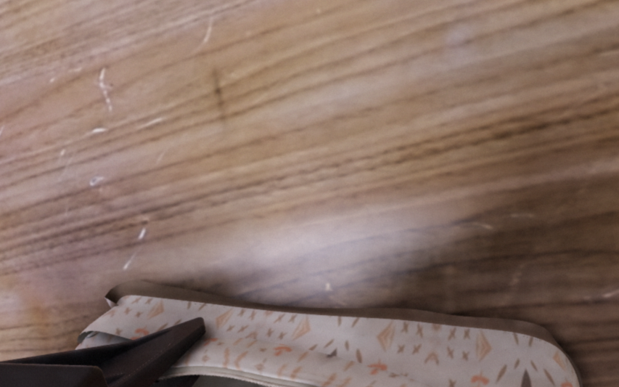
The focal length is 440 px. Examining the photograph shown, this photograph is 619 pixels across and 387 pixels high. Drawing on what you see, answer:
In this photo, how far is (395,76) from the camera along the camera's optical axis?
0.558 feet

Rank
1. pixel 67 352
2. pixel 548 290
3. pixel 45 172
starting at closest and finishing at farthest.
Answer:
1. pixel 548 290
2. pixel 67 352
3. pixel 45 172

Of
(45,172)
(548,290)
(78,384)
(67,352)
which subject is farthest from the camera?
(45,172)

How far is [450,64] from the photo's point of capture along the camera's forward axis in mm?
162

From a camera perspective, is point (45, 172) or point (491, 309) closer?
point (491, 309)

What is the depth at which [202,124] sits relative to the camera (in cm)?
20.2

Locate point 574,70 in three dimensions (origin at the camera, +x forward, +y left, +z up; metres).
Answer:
(0.147, -0.094, 0.044)

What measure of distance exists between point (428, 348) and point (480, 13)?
0.412ft

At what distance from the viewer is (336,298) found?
0.183 m

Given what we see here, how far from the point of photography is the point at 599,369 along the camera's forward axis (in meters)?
0.148

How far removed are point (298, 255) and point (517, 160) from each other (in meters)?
0.096

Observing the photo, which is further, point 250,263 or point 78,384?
point 250,263

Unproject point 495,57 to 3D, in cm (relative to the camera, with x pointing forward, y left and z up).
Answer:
(15.6, -6.9, 5.0)

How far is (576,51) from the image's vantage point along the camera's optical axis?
0.146 metres

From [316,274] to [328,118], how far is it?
6.5 cm

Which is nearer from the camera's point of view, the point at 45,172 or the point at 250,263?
the point at 250,263

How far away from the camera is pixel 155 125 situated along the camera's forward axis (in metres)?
0.211

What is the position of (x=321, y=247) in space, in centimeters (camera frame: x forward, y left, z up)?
(18.4, -0.6, -2.3)

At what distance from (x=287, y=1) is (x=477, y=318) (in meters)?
0.149

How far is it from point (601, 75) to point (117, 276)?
22.6 centimetres

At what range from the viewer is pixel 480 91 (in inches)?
6.25

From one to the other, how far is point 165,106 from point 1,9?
0.348ft

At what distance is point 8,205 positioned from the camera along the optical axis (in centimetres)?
24.5
